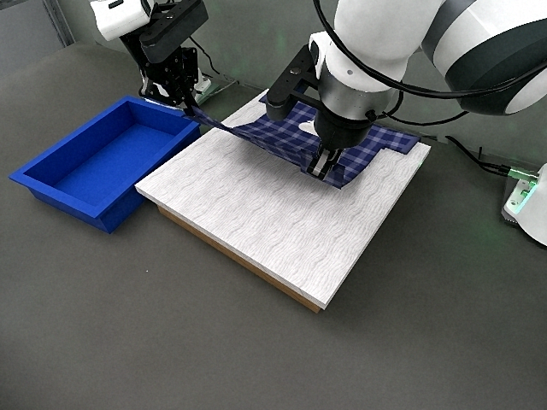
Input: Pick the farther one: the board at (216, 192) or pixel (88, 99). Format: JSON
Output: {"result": "pixel (88, 99)"}
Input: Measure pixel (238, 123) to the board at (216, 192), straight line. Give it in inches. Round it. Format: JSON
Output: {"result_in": 9}
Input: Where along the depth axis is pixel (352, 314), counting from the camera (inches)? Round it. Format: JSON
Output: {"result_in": 25}
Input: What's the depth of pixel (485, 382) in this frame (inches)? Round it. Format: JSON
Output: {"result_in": 21}
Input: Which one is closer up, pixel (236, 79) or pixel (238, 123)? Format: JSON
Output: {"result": "pixel (238, 123)"}
